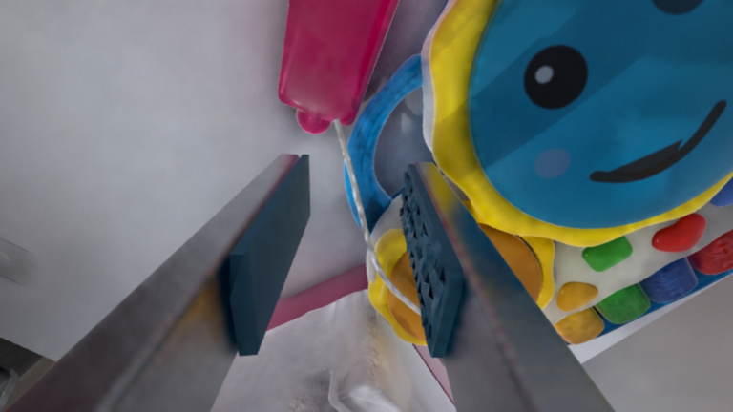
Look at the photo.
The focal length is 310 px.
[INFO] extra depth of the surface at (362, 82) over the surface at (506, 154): 3.0 centimetres.
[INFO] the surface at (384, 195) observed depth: 13.6 centimetres.
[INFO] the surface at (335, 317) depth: 15.0 centimetres.
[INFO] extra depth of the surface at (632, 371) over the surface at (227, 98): 88.7 centimetres.
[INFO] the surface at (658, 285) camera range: 13.4 centimetres.
